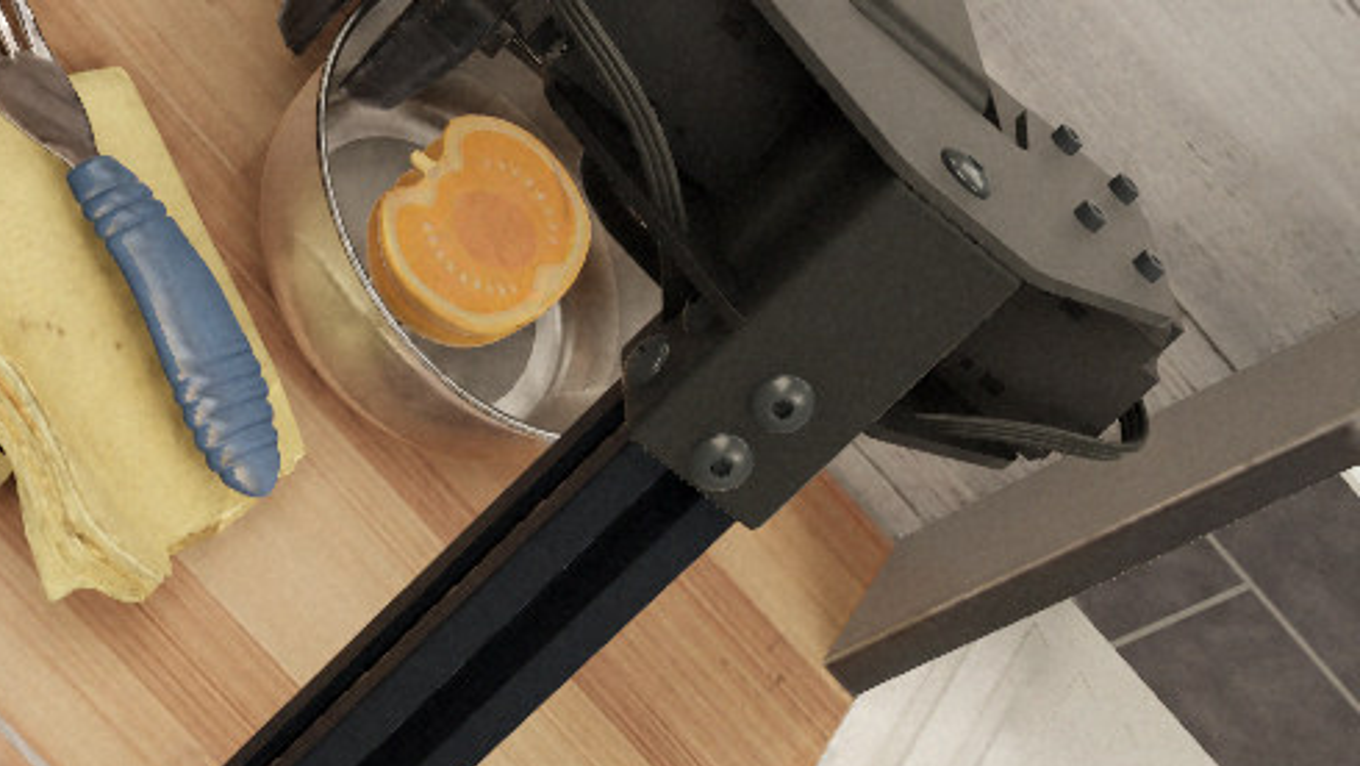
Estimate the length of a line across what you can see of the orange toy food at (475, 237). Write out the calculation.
Real span: about 4.7 cm
Endpoints: (408, 170), (547, 310)
Span in pixels = sqrt((547 - 408)^2 + (310 - 170)^2) = 197 px
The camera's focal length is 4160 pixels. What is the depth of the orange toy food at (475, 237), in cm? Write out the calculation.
Distance = focal length * real span / span in pixels = 4160 * 4.7 / 197 = 99.2 cm
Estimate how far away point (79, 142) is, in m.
0.92
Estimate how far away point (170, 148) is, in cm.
95.4
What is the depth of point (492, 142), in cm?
97.1
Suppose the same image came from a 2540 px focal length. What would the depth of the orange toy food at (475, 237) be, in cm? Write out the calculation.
Distance = focal length * real span / span in pixels = 2540 * 4.7 / 197 = 60.6 cm
